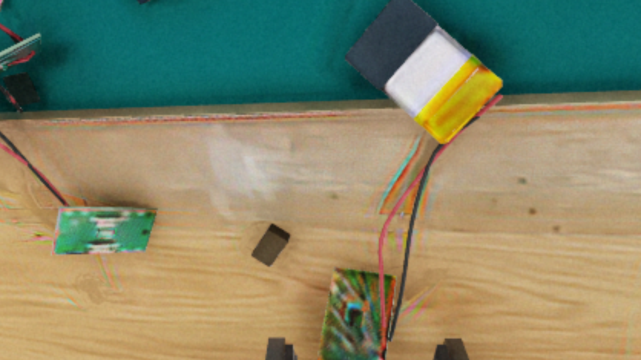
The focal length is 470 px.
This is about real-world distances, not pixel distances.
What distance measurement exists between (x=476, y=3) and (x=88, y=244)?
0.401 ft

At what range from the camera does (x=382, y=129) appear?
11.6cm

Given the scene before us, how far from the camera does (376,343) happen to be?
0.409ft

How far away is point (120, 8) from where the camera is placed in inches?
4.89

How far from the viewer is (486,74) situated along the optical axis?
10.5 cm

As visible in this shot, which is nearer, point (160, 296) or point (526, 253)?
point (526, 253)

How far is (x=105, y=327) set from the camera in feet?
0.55

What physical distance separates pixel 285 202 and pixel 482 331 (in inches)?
2.68

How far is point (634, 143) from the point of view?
0.11 m

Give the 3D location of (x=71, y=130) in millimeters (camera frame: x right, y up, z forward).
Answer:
(-72, 14, 134)

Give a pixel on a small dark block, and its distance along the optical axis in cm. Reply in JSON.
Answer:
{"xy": [266, 255], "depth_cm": 13.5}

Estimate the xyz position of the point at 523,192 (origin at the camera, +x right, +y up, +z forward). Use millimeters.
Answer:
(50, -3, 116)

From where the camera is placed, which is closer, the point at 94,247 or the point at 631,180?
the point at 631,180

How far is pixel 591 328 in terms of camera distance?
129 millimetres

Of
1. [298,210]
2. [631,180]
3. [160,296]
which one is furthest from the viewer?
[160,296]

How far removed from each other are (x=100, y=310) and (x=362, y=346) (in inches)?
3.84

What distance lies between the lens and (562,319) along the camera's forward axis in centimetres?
13.0

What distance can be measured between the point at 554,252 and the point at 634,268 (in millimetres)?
19

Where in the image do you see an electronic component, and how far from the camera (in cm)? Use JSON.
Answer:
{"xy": [410, 77], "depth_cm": 10.9}
